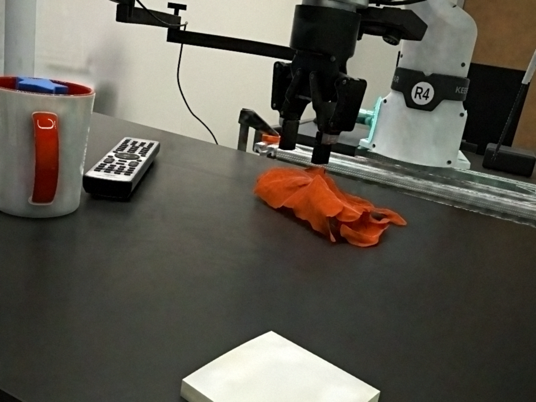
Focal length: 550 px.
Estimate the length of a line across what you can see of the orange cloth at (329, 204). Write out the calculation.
Real size ≈ 15.3 cm
Opposite edges: (268, 170), (380, 234)
Size in pixels = √((380 - 268)² + (234 - 170)²) = 129 px
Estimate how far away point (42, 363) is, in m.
0.294
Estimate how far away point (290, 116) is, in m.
0.672
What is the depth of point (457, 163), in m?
0.883
